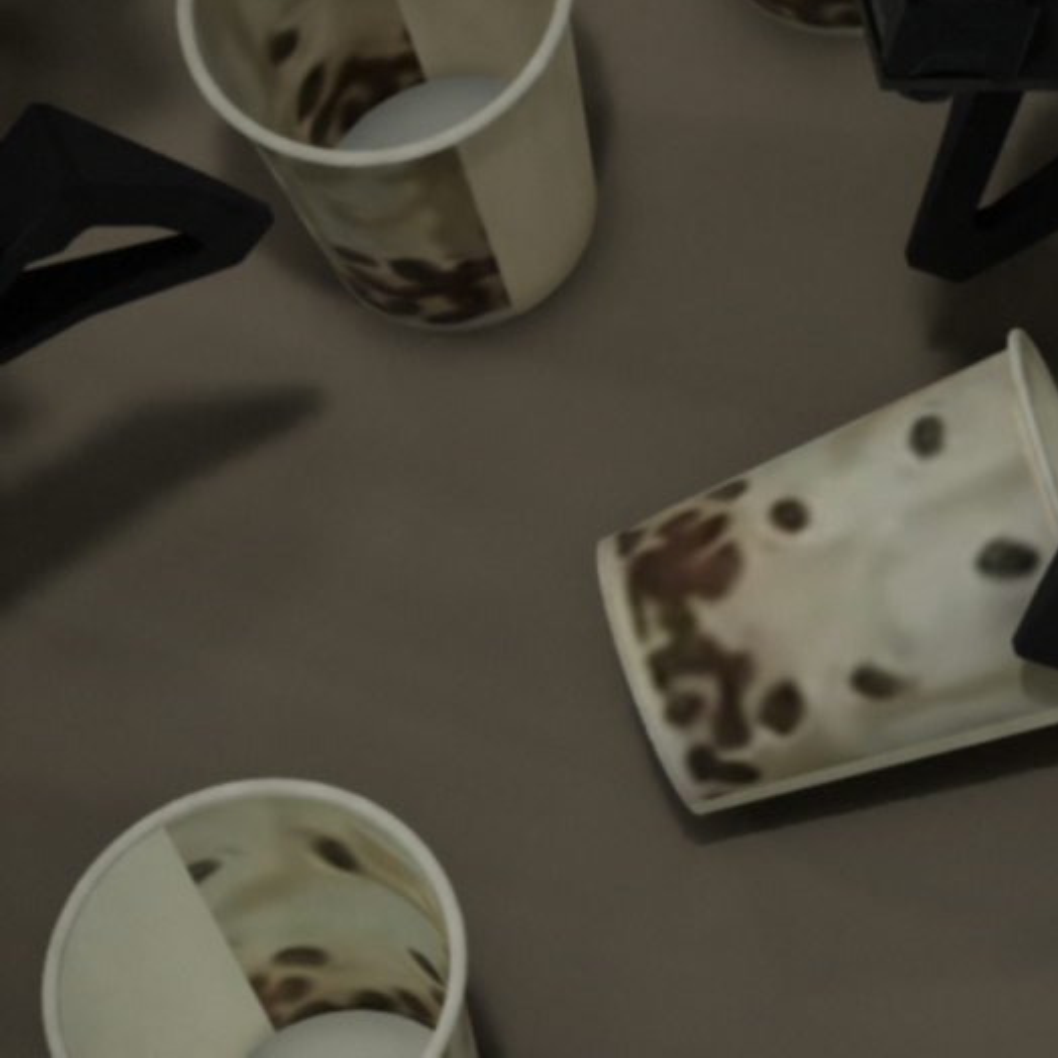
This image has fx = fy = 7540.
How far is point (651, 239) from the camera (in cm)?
153.2
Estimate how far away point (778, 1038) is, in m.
1.45
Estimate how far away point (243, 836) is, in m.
1.40
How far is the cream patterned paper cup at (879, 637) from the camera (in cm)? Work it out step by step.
Physical size ~ 6.4 cm
Edge pixels: (814, 440), (919, 758)
Size in the image = sqrt((919 - 814)**2 + (758 - 440)**2) = 335 px
Distance from the camera = focal length * physical size / size in the image = 7540 * 6.4 / 335 = 144.0 cm
